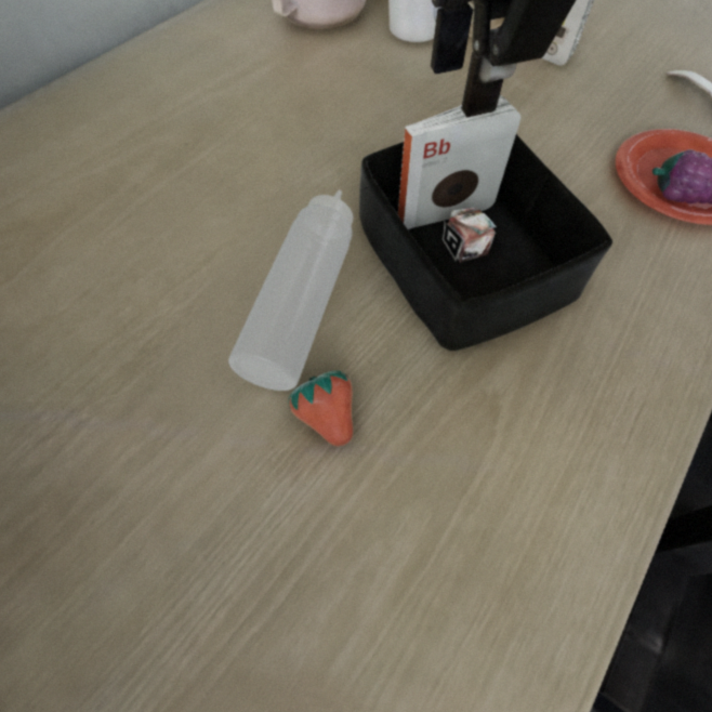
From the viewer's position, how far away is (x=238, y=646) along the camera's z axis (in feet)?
0.945

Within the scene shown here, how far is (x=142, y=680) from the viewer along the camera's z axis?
0.281 m

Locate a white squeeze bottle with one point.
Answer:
[292, 310]

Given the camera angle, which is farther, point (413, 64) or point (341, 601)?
point (413, 64)

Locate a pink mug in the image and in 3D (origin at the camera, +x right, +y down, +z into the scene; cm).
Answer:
(326, 1), at (-3.6, -42.6, 56.2)

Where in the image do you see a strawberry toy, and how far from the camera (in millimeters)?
(317,405), 314 millimeters

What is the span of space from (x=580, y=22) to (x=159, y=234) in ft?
1.658

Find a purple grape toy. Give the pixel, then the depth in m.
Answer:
[701,186], 0.418 m

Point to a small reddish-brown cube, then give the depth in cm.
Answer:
(458, 235), 37.9 cm

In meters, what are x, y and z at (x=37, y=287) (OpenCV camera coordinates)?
(-0.269, -0.059, 0.412)

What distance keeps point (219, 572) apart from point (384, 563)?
102mm

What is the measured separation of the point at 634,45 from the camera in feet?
1.902

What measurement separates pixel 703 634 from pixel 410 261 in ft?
3.336

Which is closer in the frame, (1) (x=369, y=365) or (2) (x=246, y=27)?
(1) (x=369, y=365)

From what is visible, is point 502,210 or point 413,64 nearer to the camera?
point 502,210

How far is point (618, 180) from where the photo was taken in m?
0.466

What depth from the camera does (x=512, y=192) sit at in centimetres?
42.9

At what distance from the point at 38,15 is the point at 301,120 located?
1.055 feet

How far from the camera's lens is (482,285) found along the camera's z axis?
0.396 m

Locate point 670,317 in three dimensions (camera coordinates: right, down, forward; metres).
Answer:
(0.258, -0.032, 0.390)

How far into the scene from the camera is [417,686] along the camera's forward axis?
27.7cm

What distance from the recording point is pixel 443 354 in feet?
1.234
